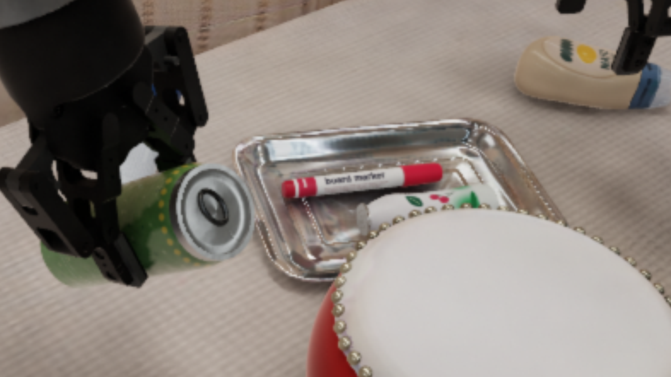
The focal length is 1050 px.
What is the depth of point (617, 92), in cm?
101.5
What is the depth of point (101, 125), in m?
0.52
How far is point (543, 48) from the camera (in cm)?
101.9
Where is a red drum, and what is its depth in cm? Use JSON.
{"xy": [548, 353], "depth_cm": 61.2}
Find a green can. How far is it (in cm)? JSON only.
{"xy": [215, 212], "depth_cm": 54.4}
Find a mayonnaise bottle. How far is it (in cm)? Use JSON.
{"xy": [543, 72], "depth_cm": 101.5}
